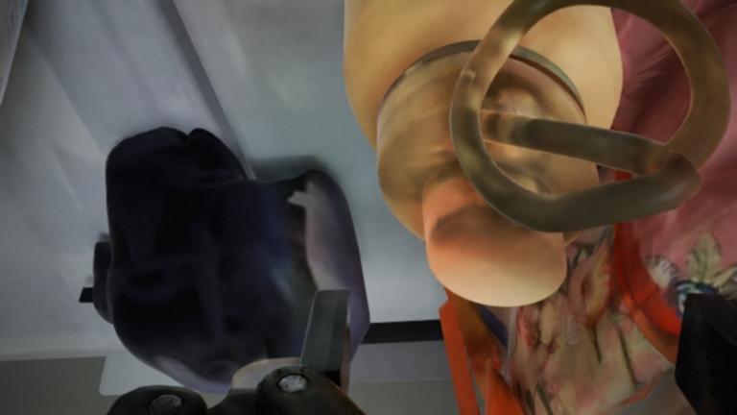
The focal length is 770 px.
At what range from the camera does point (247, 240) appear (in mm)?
498

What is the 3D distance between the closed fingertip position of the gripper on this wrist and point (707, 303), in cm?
4.2

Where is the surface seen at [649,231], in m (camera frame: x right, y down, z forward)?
(0.092, 0.008, 0.252)

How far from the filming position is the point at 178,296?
49.5cm

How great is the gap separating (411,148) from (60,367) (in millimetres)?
1055

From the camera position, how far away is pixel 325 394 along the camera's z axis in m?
0.115

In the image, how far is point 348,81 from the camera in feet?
0.763

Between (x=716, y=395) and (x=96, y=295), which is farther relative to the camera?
(x=96, y=295)

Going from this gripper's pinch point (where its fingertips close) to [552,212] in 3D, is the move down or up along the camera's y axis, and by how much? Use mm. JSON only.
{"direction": "up", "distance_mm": 23}

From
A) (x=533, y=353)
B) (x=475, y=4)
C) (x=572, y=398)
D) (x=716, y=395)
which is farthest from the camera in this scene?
(x=533, y=353)

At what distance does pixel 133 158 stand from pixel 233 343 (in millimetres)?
156

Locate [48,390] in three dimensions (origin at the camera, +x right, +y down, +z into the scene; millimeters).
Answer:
(-458, 262, 1099)

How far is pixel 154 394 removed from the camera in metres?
0.116

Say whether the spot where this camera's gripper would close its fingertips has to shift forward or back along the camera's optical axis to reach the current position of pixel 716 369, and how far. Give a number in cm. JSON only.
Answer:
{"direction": "back", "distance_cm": 2.9}

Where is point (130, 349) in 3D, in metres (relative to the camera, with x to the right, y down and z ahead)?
(-0.165, 0.098, 0.531)

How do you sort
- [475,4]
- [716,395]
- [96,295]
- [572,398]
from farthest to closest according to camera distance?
[96,295], [572,398], [475,4], [716,395]

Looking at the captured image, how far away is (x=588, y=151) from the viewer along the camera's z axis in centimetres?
15.5

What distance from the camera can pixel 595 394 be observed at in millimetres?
273

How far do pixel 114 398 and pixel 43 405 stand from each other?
104 millimetres

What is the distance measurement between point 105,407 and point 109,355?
0.223m

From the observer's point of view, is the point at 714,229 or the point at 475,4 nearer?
the point at 475,4

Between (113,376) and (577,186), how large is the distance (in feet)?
2.571

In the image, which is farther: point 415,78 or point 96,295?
point 96,295

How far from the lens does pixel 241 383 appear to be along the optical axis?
0.424ft

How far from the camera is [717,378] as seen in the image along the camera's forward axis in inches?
5.62

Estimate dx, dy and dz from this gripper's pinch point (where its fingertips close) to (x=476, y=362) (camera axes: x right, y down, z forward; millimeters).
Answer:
(36, 72, 304)
